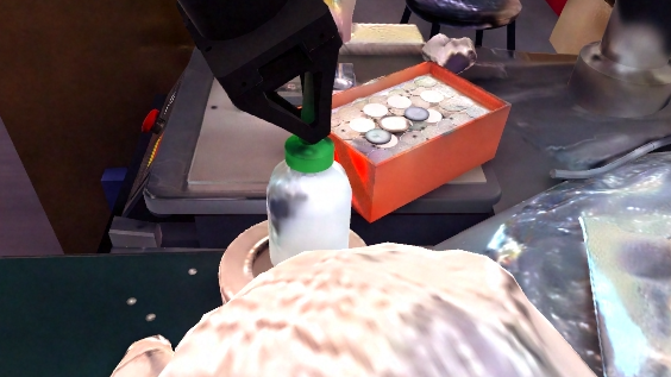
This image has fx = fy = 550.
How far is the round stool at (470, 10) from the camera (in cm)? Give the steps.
Real size ≈ 28.0 cm
Opposite edges: (404, 1), (517, 17)
Size in the image = √((517 - 404)² + (17 - 1)²) = 114 px
Distance from the camera = focal length × real size / size in the image = 550 × 28.0 / 114 = 135.1 cm
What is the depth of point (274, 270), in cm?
30.6
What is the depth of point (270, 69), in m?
0.294
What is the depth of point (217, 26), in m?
0.276
